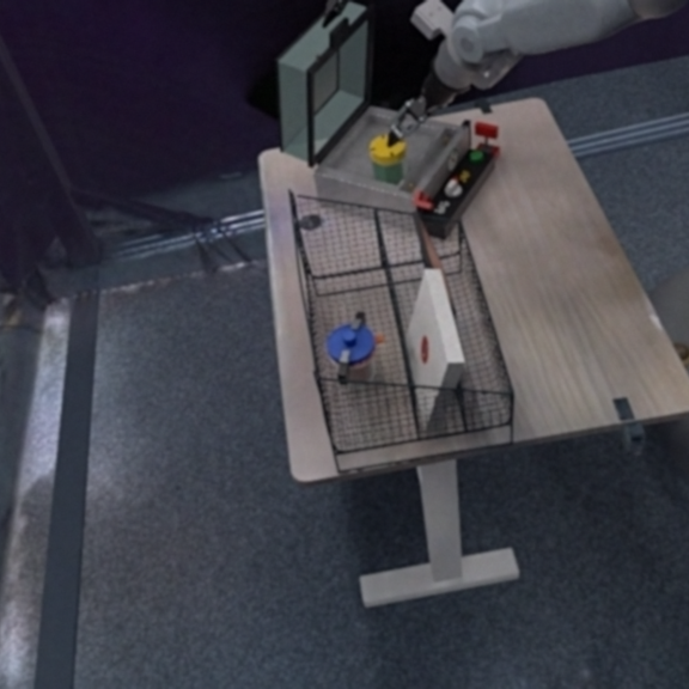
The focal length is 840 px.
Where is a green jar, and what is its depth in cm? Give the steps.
Pixel: (390, 176)
Edges: (373, 173), (407, 168)
Span in pixels = sqrt((407 - 373)**2 + (173 - 168)**2) = 34 px
Physical span ~ 6.1 cm
Distance from the camera = focal length * physical span / span in pixels = 840 * 6.1 / 34 = 150.7 cm
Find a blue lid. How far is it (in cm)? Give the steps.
Pixel: (337, 342)
Edges: (326, 344), (375, 344)
Span in pixels = 375 - 326 = 49 px
Physical span ~ 7.1 cm
Distance from the camera = focal length * physical span / span in pixels = 840 * 7.1 / 49 = 121.7 cm
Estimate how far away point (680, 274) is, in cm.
187.8
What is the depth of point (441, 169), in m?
1.499
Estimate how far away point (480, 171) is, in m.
1.535
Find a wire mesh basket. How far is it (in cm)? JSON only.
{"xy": [409, 385], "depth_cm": 106.7}
